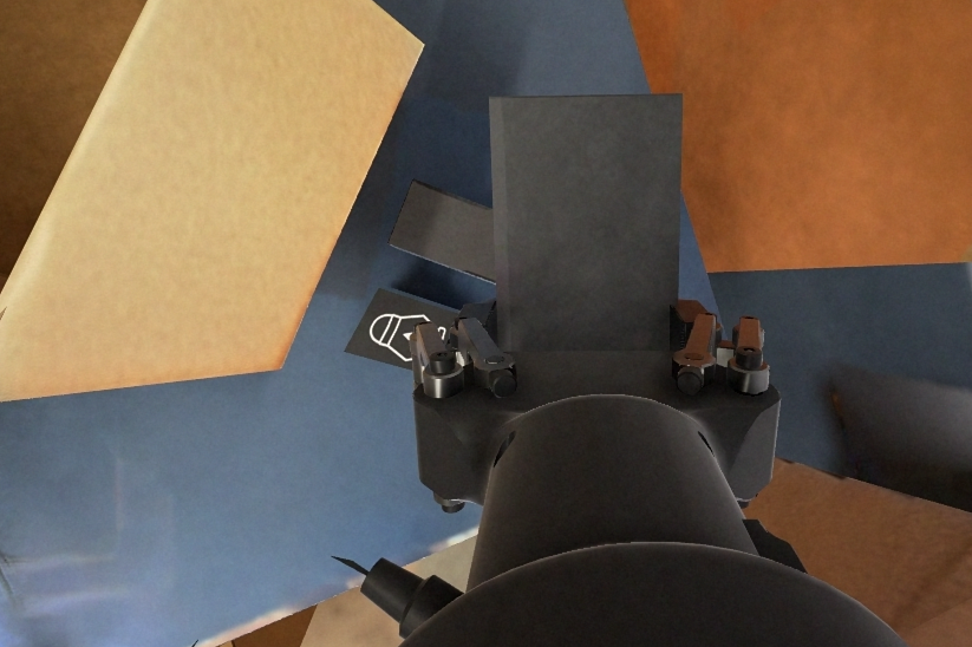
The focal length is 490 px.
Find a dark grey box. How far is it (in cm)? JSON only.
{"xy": [554, 249], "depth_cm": 19.1}
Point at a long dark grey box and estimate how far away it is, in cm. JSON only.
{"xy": [458, 227], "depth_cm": 51.5}
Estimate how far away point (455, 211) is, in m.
0.514
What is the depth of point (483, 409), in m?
0.115
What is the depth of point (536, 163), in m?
0.187
